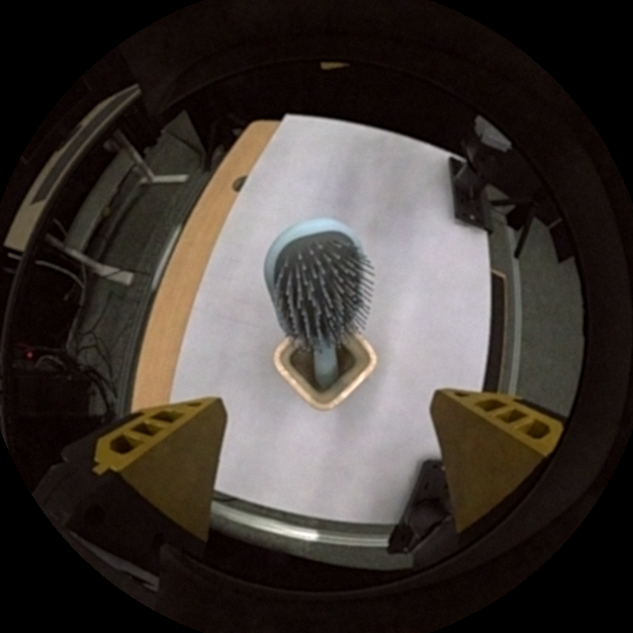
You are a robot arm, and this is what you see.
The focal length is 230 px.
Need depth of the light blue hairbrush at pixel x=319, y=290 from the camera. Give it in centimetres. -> About 15.6 cm
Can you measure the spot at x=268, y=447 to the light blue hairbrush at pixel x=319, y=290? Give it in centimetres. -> About 25.7 cm
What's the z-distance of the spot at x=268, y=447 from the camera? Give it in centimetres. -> About 29.2 cm
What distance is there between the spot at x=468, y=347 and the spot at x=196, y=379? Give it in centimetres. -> About 43.2 cm
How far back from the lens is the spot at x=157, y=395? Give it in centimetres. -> About 31.9 cm
